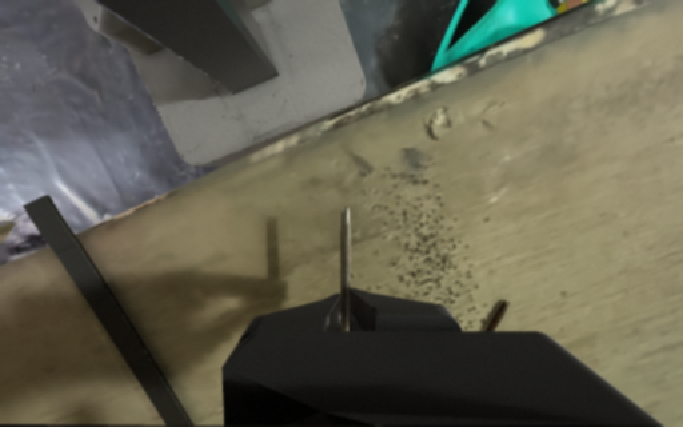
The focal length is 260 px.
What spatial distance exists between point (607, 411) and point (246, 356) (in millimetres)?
59

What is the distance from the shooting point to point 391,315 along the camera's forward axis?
58mm

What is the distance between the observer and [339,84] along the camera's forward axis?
2.043ft

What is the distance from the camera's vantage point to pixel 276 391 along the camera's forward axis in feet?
0.149

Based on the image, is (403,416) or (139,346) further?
(139,346)

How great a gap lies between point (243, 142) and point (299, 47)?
0.260 m

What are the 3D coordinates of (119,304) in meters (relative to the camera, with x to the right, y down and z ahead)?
(-0.148, 0.061, 0.173)

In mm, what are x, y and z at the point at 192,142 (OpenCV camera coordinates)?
(-371, -178, 649)

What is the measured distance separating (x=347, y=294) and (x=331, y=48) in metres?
0.641

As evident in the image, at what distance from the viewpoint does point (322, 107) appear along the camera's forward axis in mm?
634

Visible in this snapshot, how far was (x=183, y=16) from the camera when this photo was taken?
0.336m

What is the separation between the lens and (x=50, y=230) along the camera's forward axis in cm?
16.1

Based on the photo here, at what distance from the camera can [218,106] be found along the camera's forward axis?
0.634 meters

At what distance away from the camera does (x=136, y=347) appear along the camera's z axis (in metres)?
0.177

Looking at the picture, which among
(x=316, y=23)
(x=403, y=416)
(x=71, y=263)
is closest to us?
(x=403, y=416)

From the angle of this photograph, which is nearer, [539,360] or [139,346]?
[539,360]

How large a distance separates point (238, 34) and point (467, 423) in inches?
20.55
